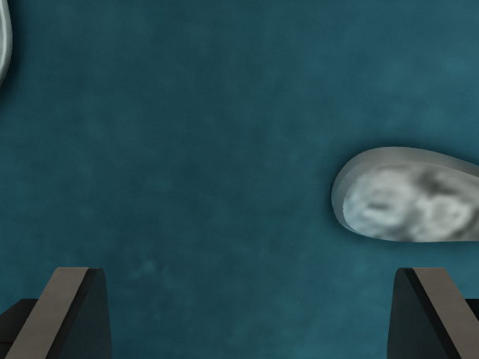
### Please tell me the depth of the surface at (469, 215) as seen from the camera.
9.6 inches

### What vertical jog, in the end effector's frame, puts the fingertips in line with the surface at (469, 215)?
1.7 inches down

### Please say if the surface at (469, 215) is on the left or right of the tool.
Right

